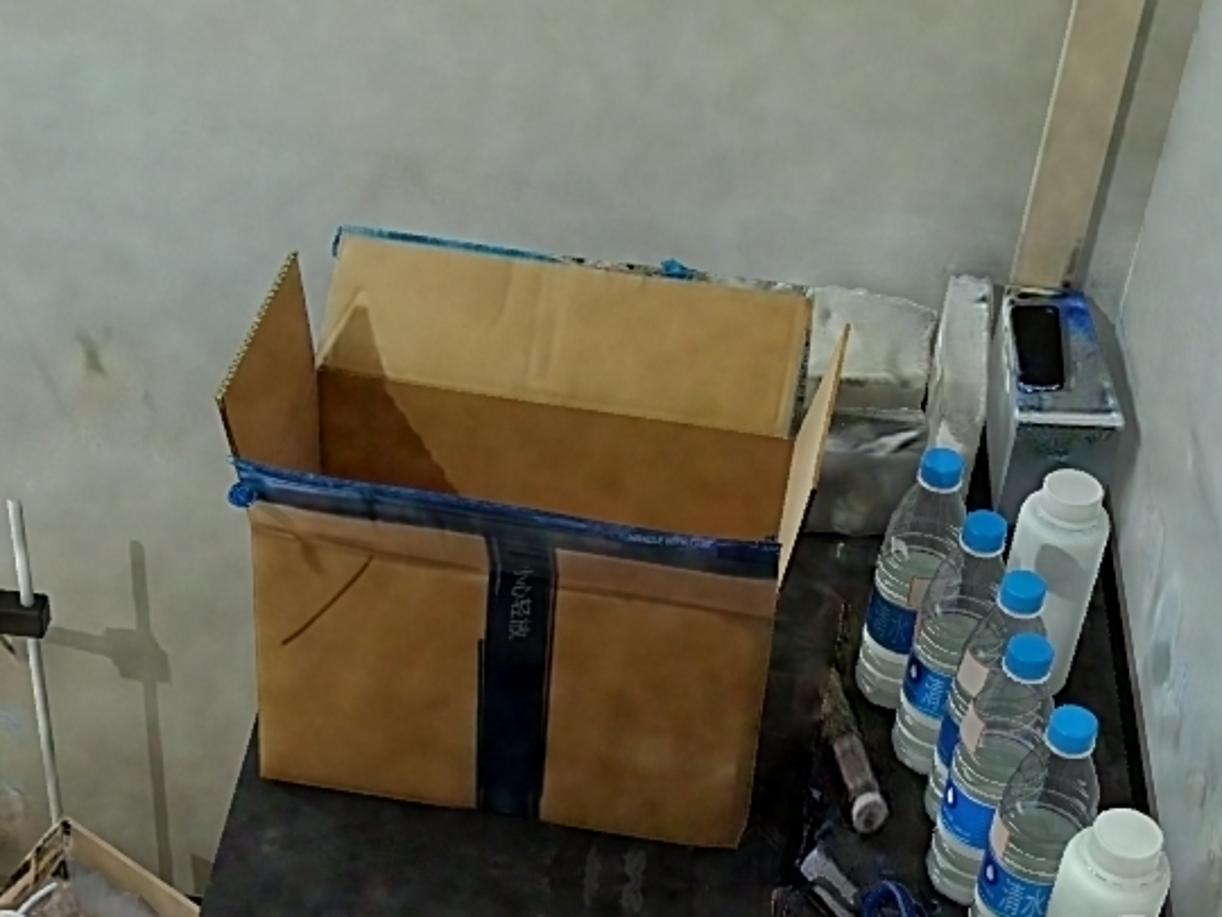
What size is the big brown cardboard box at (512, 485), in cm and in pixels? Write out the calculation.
Actual size ≈ 40.2 cm
Edges: (462, 808), (549, 253)
Size in the image = √((549 − 462)² + (808 − 253)²) = 562 px
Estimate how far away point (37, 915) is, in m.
2.21
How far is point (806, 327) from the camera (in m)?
1.56
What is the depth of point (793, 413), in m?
1.55
